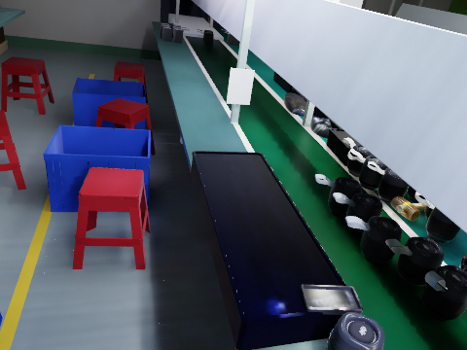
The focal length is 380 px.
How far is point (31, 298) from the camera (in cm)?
185.3
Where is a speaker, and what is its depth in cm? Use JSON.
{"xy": [390, 188], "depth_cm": 165.5}
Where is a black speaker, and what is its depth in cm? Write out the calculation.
Position in the image: (376, 254)
Edge pixels: (373, 217), (373, 263)
Span in pixels = 263 - 217 = 46 px
Real span: about 16.0 cm
Distance = focal length * real span / span in pixels = 380 * 16.0 / 46 = 132.2 cm
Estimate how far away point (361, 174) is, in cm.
177.8
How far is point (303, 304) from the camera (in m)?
0.96
